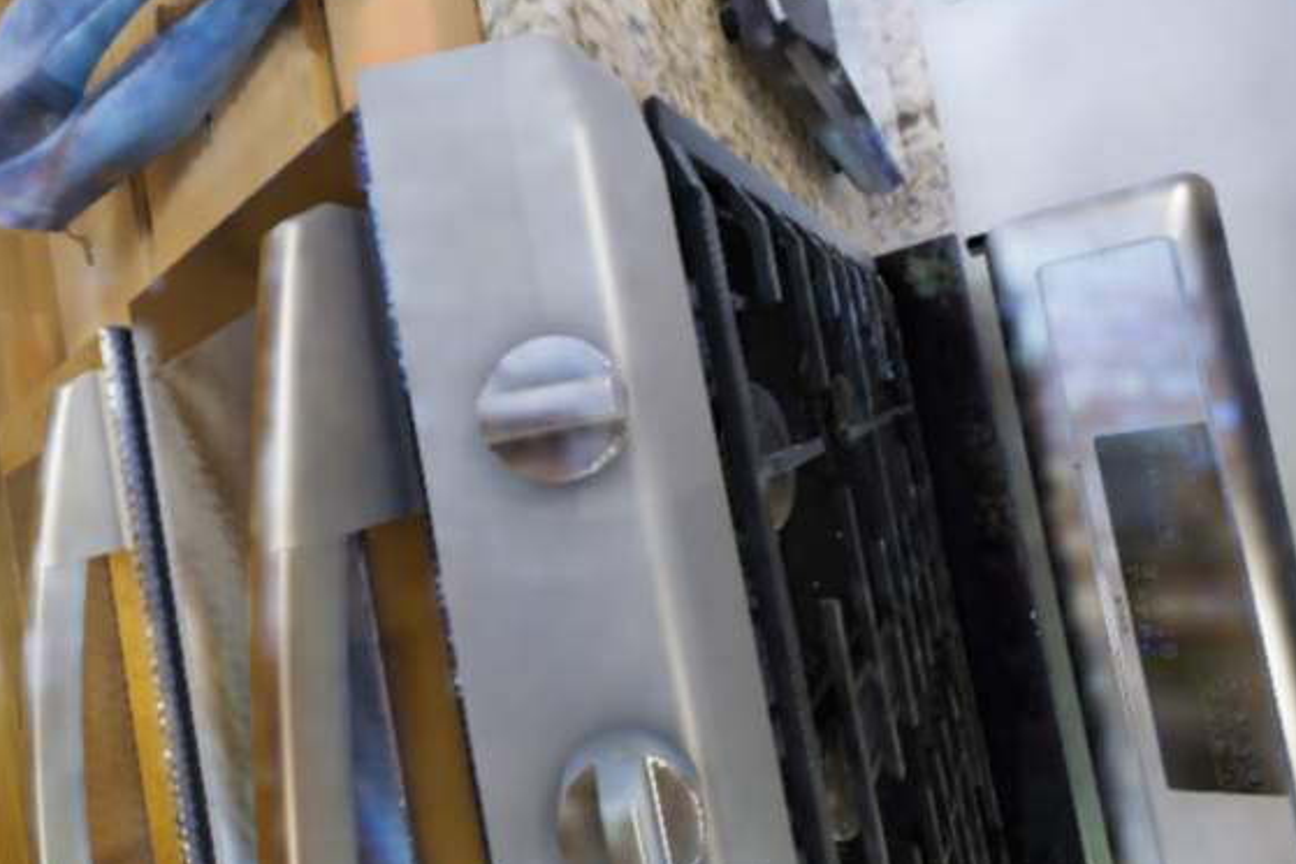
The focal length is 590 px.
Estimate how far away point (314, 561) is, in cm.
18.9
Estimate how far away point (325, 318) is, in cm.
20.7
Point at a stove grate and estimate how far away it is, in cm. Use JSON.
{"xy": [685, 151], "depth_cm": 26.2}
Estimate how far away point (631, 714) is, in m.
0.190
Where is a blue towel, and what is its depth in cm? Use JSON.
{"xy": [42, 174], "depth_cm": 44.7}
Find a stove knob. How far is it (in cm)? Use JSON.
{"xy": [541, 399], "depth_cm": 15.9}
